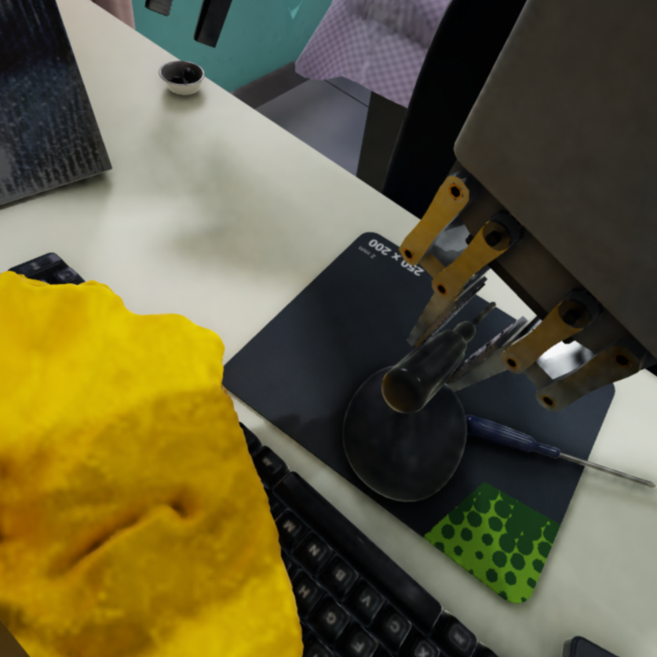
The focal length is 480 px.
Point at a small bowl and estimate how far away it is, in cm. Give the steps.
Pixel: (177, 67)
Opposite edges: (159, 69), (200, 83)
Apparent size = √((200 - 159)² + (83 - 69)²) = 43 px
Actual size ≈ 4.2 cm
Distance = focal length · actual size / apparent size = 480 · 4.2 / 43 = 46.9 cm
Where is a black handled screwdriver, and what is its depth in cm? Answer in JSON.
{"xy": [422, 369], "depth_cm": 21.6}
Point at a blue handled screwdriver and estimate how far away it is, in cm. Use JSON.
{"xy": [506, 434], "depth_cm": 33.0}
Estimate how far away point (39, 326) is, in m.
0.277
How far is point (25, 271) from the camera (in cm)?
32.6
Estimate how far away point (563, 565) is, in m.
0.304
